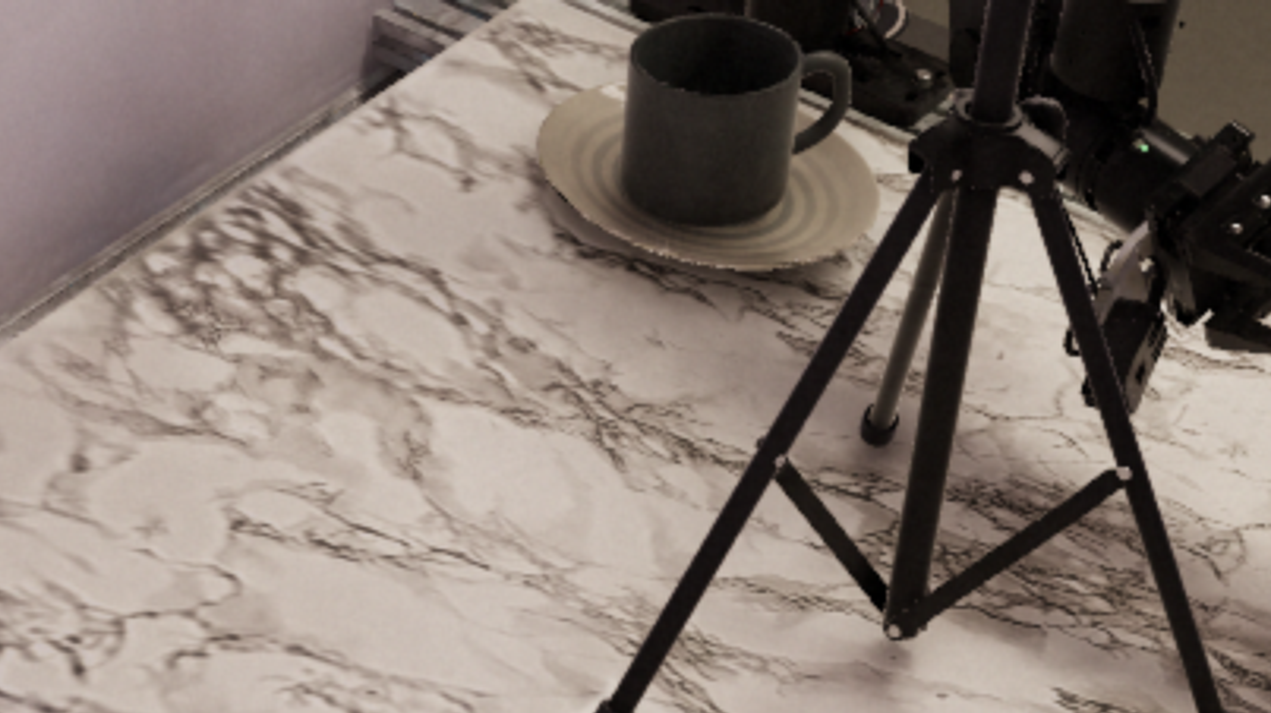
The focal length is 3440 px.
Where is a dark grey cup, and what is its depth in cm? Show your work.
Position in the image: (689, 111)
Opposite edges: (726, 226), (744, 19)
Size in pixels = √((744 - 726)² + (226 - 19)²) = 208 px
Actual size ≈ 12.0 cm
Depth = focal length × actual size / size in pixels = 3440 × 12.0 / 208 = 198.5 cm
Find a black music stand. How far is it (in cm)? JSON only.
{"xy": [1007, 137], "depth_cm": 146.7}
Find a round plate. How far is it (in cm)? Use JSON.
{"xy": [578, 137], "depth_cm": 195.6}
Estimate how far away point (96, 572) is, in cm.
163.0
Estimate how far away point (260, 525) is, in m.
1.673
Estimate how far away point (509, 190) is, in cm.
192.3
